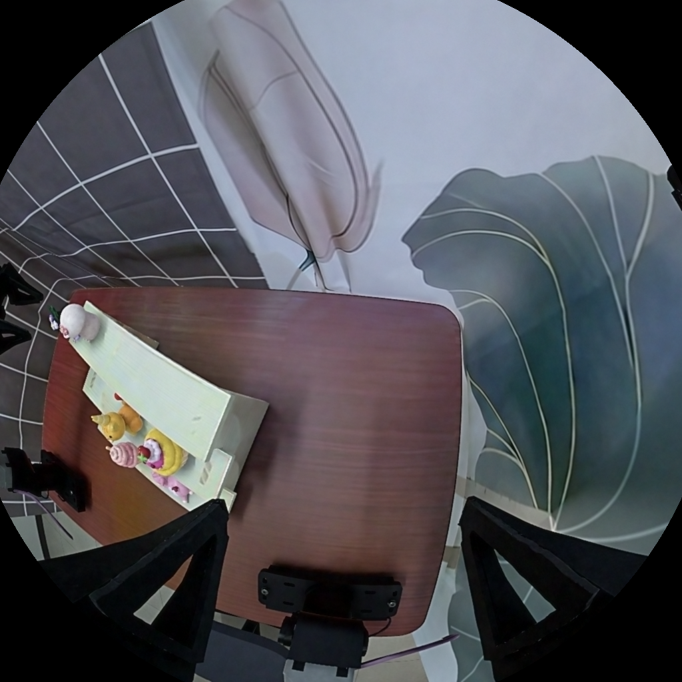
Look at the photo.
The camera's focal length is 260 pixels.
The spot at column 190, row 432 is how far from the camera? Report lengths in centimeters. 18.8
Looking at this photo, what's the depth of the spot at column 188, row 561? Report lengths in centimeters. 27.3
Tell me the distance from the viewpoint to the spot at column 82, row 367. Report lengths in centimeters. 38.2
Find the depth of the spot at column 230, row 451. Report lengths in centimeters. 27.2
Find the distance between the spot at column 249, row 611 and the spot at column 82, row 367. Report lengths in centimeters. 61.0
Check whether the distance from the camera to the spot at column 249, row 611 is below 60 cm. yes
